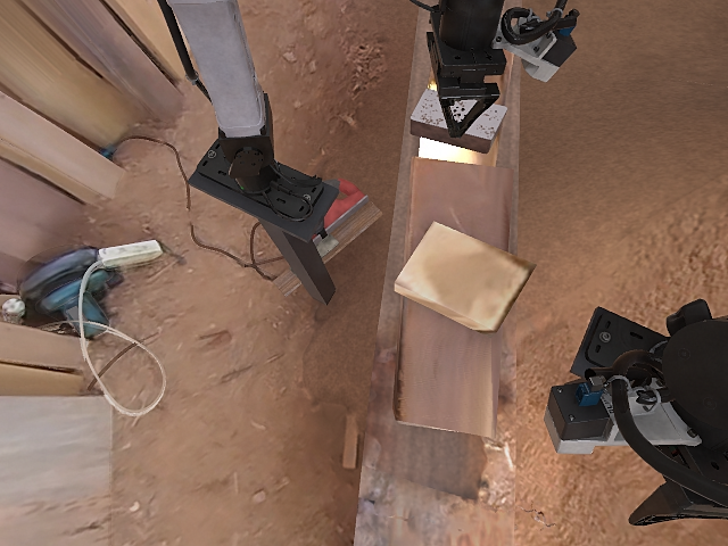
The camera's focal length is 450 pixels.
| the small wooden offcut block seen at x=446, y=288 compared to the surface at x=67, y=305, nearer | the small wooden offcut block seen at x=446, y=288 |
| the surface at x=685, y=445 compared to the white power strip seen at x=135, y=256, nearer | the surface at x=685, y=445 |
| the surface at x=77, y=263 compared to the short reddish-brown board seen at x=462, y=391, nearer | the short reddish-brown board seen at x=462, y=391 |
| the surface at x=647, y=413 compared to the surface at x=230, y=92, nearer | the surface at x=647, y=413 |
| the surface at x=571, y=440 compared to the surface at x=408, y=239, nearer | the surface at x=571, y=440 |
